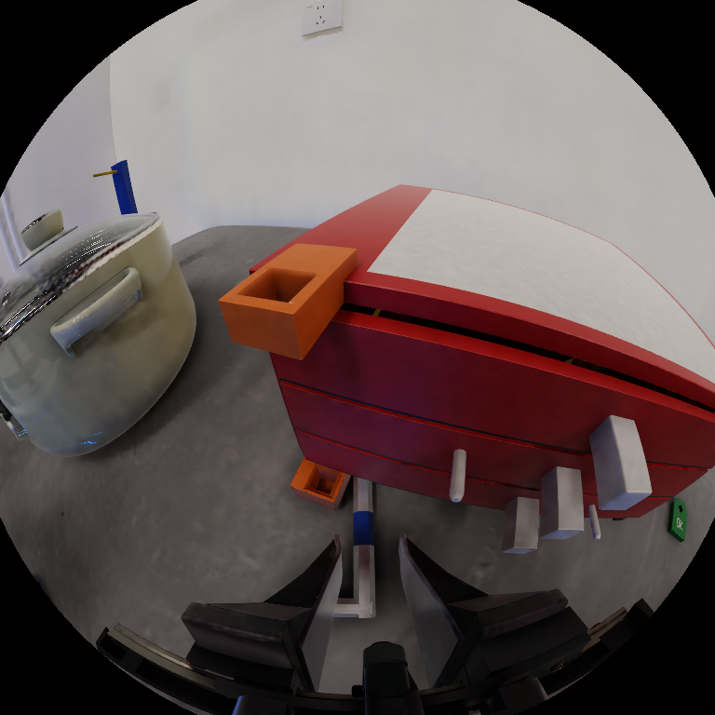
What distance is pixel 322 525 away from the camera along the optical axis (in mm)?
135

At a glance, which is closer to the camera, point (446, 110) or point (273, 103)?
point (446, 110)

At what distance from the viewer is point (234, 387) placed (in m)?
0.212

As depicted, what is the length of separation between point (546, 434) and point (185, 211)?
990 millimetres

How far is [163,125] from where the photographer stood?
1.497ft

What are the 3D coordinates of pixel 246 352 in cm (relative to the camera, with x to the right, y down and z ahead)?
(-10.7, -0.5, 24.5)

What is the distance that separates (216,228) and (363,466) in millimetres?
754

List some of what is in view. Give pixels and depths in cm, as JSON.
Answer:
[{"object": "hex key", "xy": [365, 583], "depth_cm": 10.3}, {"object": "beige pot", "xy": [129, 328], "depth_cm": 13.8}, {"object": "clear glass lid", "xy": [87, 249], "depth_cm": 10.2}, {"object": "chest", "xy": [433, 367], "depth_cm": 6.8}, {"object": "stand", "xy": [120, 169], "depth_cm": 23.0}]

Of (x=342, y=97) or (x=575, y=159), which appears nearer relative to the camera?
(x=575, y=159)

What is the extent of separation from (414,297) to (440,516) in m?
0.138

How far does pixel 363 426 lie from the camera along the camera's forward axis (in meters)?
0.098

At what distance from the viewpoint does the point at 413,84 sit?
0.274 meters

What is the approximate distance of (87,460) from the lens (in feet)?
0.462

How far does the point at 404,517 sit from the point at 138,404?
0.202 metres

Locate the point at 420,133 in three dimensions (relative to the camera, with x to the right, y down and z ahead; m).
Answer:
(0.106, -0.377, 0.336)

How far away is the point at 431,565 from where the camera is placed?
7.9cm

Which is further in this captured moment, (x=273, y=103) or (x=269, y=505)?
(x=273, y=103)

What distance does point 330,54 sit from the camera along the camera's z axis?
265mm
